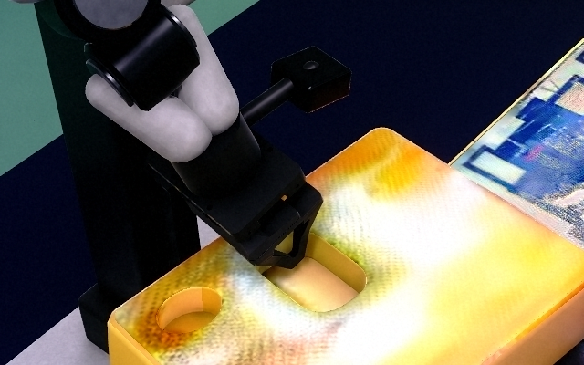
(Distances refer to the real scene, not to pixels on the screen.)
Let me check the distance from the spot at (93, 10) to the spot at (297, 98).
0.185 m.
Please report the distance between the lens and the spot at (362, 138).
0.904 m.
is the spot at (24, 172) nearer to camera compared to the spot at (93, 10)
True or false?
False.
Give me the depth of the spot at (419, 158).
0.881 m.
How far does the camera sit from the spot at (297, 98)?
0.767 m.
